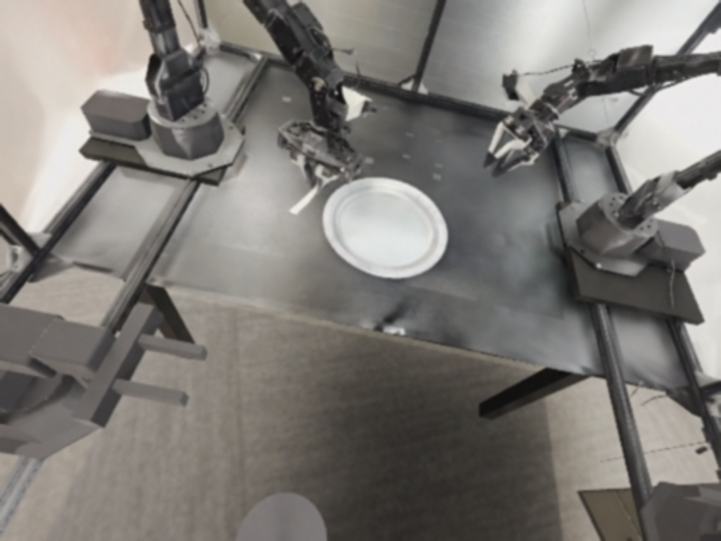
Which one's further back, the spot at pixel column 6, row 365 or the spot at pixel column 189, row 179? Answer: the spot at pixel column 189, row 179
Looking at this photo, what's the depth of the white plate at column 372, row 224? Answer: 78.5 cm
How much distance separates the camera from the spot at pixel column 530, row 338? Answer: 69.9 cm
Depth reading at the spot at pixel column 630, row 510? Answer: 107.6 cm
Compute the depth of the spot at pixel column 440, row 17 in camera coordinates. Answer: 89.2 cm
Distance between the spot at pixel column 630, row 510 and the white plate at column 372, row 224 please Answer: 114.0 cm
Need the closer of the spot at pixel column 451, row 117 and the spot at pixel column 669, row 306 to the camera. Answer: the spot at pixel column 669, row 306
